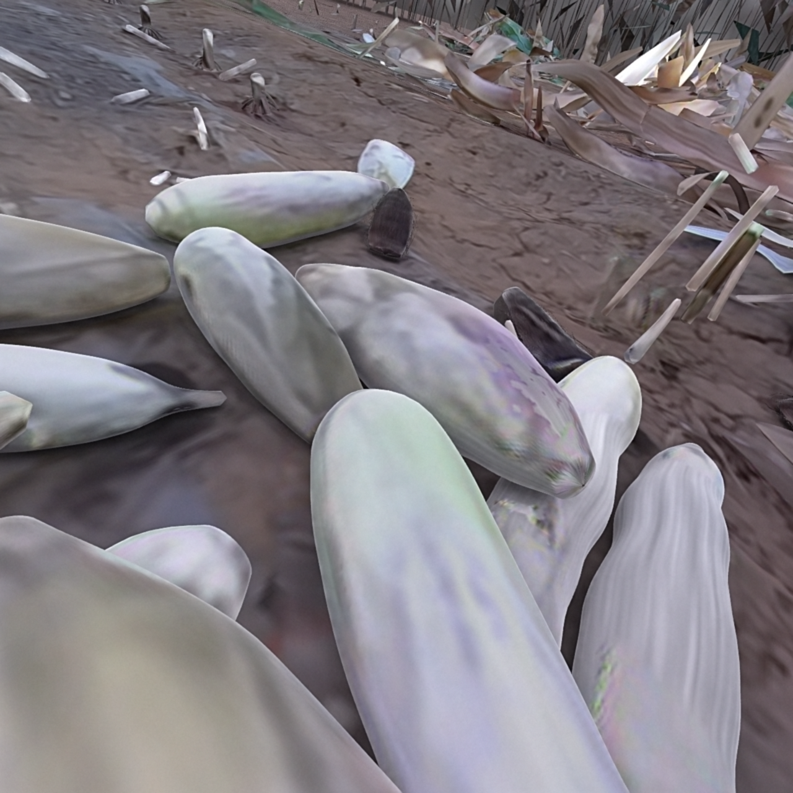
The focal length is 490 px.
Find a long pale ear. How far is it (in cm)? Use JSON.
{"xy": [427, 660], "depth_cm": 10.1}
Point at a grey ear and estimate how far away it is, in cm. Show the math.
Location: (289, 347)
Opposite edges: (224, 361), (307, 292)
Span in the image = √((307 − 224)² + (361 − 292)²) = 108 px
Physical span ≈ 5.4 cm
Distance = focal length × physical span / span in the image = 490 × 5.4 / 108 = 24.5 cm
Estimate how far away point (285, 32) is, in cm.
134.0
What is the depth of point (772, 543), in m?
0.28
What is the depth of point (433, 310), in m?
0.22
